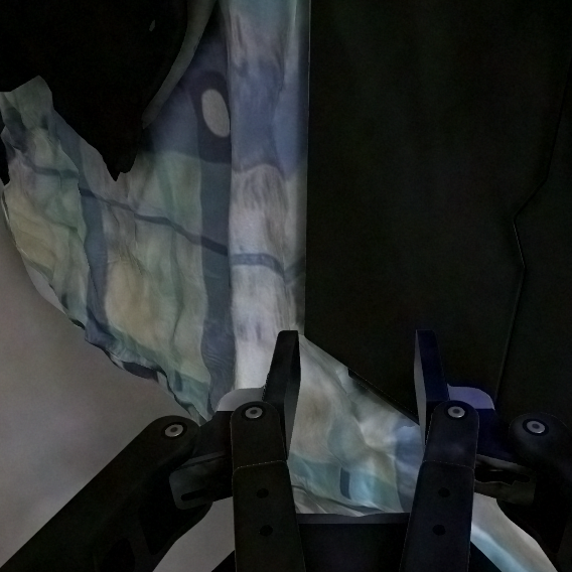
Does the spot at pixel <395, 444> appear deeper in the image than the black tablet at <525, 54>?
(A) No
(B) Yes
(B)
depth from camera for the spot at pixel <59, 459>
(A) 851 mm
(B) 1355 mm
(B)
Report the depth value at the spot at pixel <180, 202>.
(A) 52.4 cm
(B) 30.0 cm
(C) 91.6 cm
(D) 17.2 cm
(A)
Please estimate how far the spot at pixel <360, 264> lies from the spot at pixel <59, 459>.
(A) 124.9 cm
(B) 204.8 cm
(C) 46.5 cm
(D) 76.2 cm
(A)
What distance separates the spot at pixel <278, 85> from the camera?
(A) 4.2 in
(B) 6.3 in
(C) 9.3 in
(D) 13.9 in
(D)
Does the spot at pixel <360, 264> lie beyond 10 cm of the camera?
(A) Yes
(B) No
(A)
